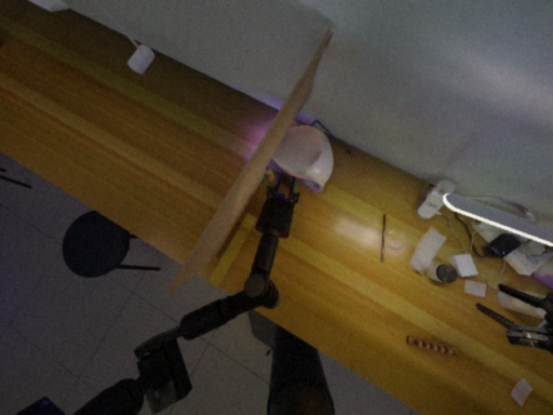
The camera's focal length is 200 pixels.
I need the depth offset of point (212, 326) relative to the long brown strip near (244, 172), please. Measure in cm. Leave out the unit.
13.5

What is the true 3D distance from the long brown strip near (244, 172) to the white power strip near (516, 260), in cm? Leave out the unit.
81.4

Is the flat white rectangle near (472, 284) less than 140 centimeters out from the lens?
Yep.

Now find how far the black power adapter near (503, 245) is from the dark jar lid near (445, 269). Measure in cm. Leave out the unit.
17.1

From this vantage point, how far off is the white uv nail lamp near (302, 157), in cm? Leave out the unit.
58.4

